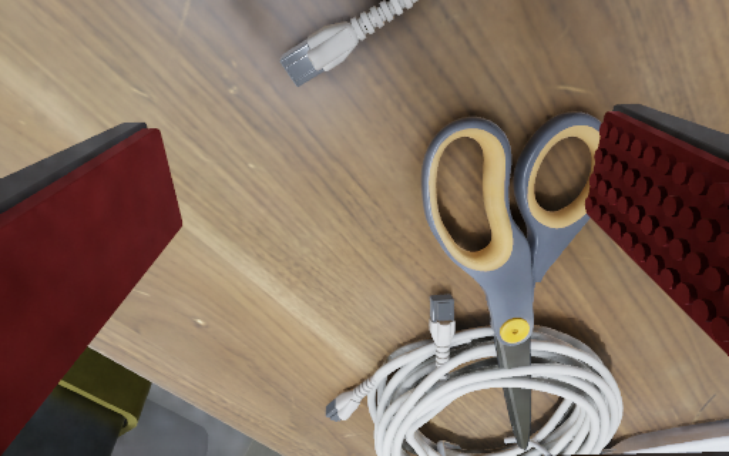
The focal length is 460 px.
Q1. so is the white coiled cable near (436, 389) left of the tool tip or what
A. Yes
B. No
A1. B

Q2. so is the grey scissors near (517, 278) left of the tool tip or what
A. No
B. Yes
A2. A

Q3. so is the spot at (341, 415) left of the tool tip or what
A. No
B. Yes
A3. B

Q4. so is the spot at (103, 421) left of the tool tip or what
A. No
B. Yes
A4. B

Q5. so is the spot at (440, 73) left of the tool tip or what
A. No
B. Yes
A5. A

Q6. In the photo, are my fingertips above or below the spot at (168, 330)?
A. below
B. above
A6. B

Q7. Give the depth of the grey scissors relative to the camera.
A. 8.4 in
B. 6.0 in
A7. A

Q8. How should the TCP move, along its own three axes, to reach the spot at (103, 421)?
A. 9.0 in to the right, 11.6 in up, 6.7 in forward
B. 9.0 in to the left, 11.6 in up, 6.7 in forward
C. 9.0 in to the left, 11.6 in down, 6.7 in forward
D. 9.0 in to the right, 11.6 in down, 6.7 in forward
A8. C

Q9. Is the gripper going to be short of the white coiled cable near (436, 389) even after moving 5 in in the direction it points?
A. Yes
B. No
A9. B

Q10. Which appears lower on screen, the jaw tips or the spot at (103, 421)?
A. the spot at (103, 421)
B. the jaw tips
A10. A

